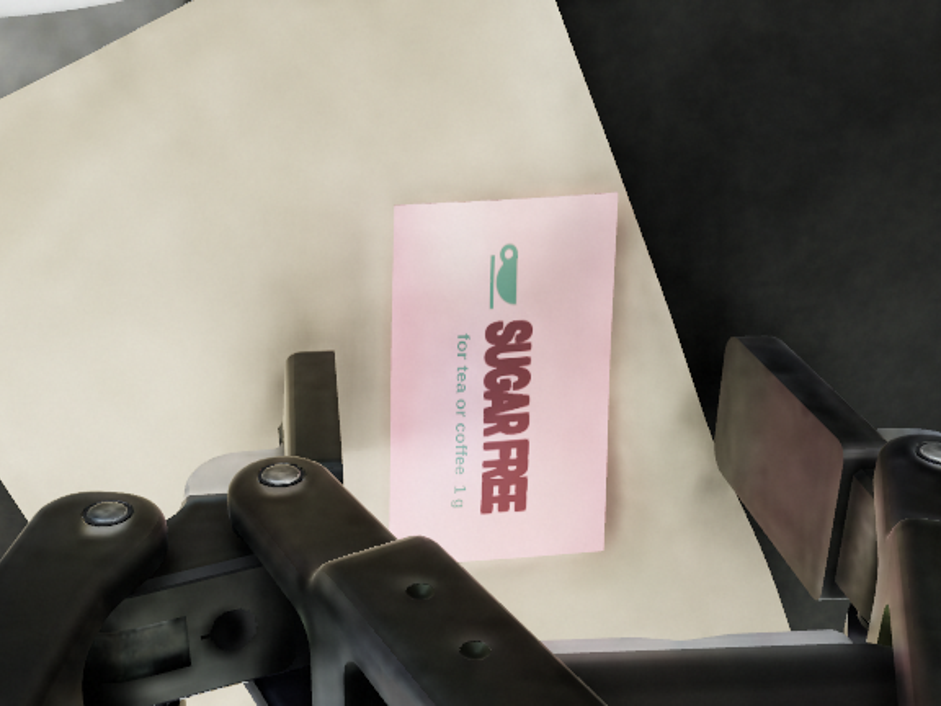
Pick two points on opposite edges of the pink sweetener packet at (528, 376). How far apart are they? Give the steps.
True span ≈ 3.3 cm
Endpoints: (390, 374), (609, 378)
Span in pixels = √((609 - 390)² + (378 - 374)²) = 219 px
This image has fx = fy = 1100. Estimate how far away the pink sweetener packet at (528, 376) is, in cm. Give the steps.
Depth = focal length × true span / span in pixels = 1100 × 3.3 / 219 = 16.6 cm
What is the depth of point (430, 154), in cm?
15.6
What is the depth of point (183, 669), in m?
0.12
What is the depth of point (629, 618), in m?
0.19
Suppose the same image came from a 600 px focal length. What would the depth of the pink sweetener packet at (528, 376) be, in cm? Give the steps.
Depth = focal length × true span / span in pixels = 600 × 3.3 / 219 = 9.0 cm
